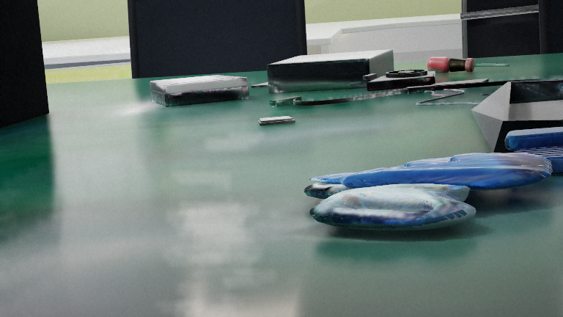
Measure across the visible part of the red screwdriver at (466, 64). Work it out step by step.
Real size ≈ 12.8 cm
Opposite edges: (427, 64), (509, 64)
Size in pixels = 509 - 427 = 82 px
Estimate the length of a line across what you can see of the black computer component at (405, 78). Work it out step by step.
Real size ≈ 9.9 cm
Opposite edges: (367, 82), (435, 76)
Size in pixels = sqrt((435 - 367)^2 + (82 - 76)^2) = 68 px
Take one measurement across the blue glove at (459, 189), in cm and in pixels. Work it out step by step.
Real size ≈ 15.9 cm
Opposite edges: (309, 210), (549, 177)
Size in pixels = sqrt((549 - 309)^2 + (210 - 177)^2) = 242 px
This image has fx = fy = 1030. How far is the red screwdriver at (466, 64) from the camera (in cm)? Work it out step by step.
Depth = focal length * real size / size in pixels = 1030 * 12.8 / 82 = 160.8 cm
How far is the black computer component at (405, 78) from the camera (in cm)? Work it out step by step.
Depth = focal length * real size / size in pixels = 1030 * 9.9 / 68 = 150.0 cm
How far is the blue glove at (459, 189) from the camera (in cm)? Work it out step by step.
Depth = focal length * real size / size in pixels = 1030 * 15.9 / 242 = 67.7 cm
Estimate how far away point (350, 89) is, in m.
1.50
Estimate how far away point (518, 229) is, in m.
0.60
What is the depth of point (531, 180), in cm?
65.5
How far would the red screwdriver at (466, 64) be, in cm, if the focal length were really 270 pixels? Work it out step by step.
Depth = focal length * real size / size in pixels = 270 * 12.8 / 82 = 42.1 cm
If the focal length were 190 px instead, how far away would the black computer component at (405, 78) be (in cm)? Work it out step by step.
Depth = focal length * real size / size in pixels = 190 * 9.9 / 68 = 27.7 cm
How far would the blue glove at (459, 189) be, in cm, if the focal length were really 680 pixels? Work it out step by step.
Depth = focal length * real size / size in pixels = 680 * 15.9 / 242 = 44.7 cm
